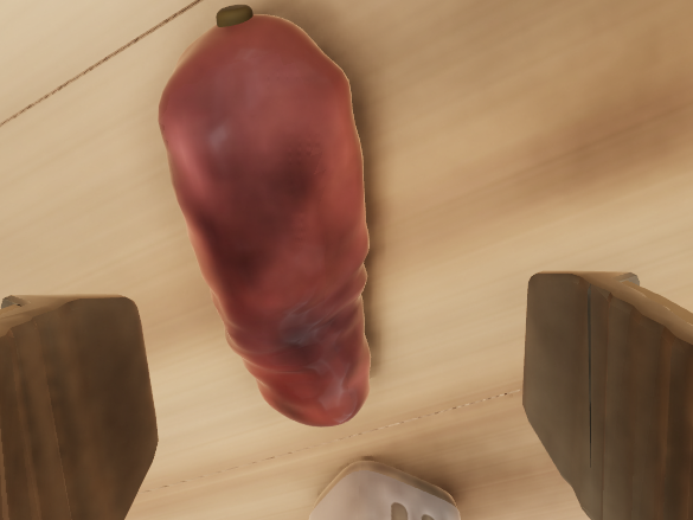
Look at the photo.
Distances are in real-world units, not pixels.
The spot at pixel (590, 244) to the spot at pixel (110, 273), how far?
14.9 centimetres

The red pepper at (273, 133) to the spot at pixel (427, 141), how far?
4.8 centimetres

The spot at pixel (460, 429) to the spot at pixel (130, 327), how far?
15.6 centimetres

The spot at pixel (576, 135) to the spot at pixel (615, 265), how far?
4.6 centimetres

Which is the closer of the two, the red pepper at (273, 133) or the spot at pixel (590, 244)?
the red pepper at (273, 133)

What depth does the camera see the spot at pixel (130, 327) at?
7.7 centimetres

